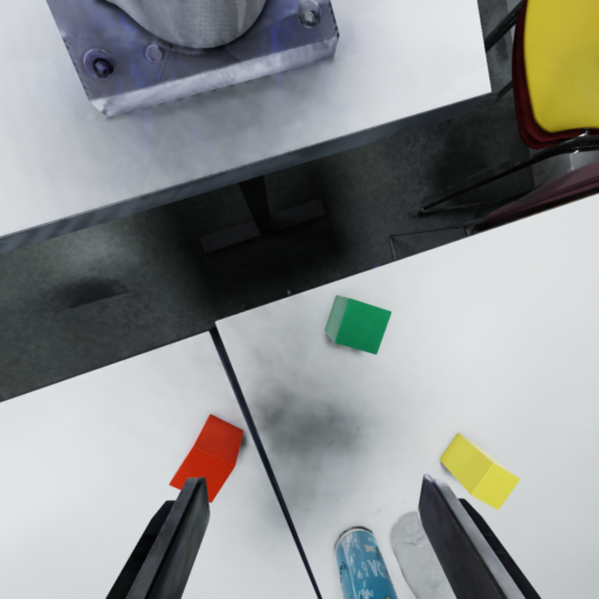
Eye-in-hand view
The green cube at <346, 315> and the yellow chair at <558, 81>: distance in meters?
0.886 m
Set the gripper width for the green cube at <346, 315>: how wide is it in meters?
0.066 m
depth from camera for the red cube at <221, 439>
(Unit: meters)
0.223 m
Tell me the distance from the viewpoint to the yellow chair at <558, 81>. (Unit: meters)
0.490 m
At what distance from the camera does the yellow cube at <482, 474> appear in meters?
0.241 m
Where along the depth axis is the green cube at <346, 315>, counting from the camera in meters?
0.200 m
